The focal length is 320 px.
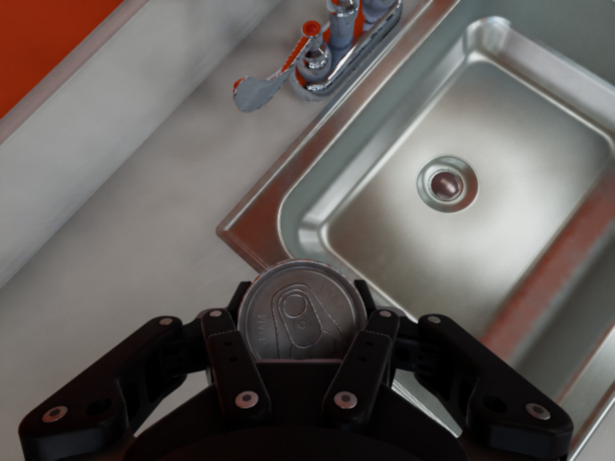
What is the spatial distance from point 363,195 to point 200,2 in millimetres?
270

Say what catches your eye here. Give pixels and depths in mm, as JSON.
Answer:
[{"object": "hot handle", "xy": [313, 62], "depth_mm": 306}]

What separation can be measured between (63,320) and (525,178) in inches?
21.82

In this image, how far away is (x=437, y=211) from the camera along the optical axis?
424mm

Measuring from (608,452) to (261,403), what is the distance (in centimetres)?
34.9

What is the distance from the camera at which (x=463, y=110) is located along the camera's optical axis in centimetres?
44.3

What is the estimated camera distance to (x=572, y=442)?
26.8 centimetres

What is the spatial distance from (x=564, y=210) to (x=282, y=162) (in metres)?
0.36

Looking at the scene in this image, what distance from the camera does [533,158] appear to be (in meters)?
0.42

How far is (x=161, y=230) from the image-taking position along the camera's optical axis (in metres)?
0.33

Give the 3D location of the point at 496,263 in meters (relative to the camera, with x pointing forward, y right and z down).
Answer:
(0.403, 0.235, 0.041)

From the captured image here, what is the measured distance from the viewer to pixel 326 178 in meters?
0.40

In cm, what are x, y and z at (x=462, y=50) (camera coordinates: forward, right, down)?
(44.6, 21.3, -24.8)

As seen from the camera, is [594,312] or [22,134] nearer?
[22,134]

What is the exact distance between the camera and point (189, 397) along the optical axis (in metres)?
0.30

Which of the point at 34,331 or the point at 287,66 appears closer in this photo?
the point at 287,66

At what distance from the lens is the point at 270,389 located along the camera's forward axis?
96 mm

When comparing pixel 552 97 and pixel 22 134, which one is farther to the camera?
pixel 552 97
